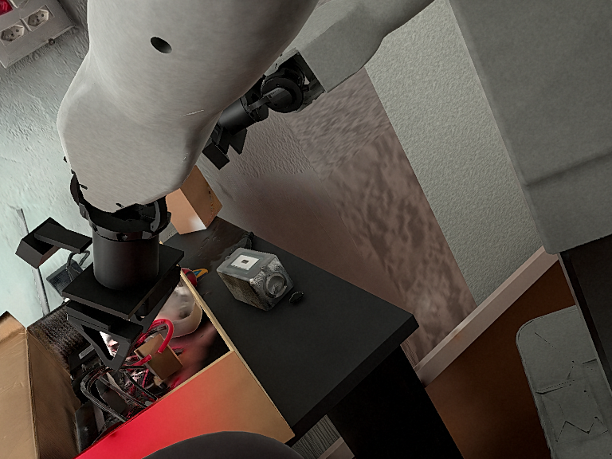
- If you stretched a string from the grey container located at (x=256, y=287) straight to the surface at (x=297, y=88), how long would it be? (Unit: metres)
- 0.320 metres
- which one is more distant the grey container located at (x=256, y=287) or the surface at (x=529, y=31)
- The grey container located at (x=256, y=287)
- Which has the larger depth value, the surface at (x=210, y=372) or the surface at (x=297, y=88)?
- The surface at (x=297, y=88)
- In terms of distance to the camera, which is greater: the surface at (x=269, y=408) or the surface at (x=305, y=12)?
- The surface at (x=269, y=408)
